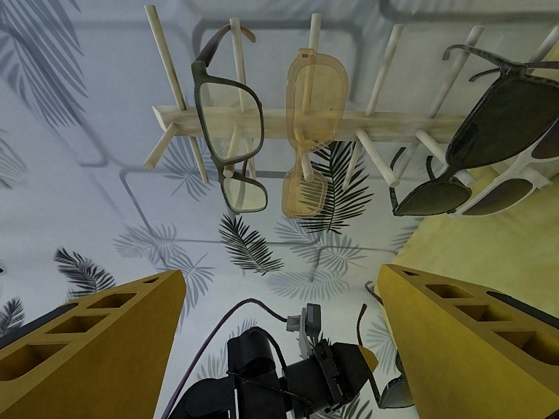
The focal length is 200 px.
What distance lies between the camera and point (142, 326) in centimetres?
6.6

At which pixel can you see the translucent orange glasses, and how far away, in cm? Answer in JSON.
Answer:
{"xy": [314, 76], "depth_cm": 13.0}

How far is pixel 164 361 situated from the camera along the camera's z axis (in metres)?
0.078

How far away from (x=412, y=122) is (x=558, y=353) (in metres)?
0.208

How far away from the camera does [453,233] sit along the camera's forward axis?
316 mm

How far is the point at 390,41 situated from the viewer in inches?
6.25

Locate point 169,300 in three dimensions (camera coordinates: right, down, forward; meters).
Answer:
(-0.047, 0.039, 0.083)

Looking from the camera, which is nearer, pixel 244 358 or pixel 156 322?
pixel 156 322

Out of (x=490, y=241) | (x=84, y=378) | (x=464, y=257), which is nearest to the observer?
(x=84, y=378)

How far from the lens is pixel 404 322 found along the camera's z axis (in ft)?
0.247

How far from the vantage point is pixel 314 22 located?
0.150m

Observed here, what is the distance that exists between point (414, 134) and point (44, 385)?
0.278 metres

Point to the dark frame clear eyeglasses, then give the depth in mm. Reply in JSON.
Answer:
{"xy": [239, 141], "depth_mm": 134}

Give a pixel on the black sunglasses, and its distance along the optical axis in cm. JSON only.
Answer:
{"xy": [493, 127], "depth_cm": 13.2}

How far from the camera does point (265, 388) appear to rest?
0.253 meters

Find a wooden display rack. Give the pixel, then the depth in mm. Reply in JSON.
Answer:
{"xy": [418, 125], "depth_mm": 200}

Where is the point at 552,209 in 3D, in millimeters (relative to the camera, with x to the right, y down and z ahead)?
(283, 0, 203)

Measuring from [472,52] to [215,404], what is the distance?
1.356 feet

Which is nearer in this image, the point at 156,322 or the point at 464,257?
the point at 156,322

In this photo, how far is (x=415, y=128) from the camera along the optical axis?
20.2 cm

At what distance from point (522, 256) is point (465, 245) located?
0.069m
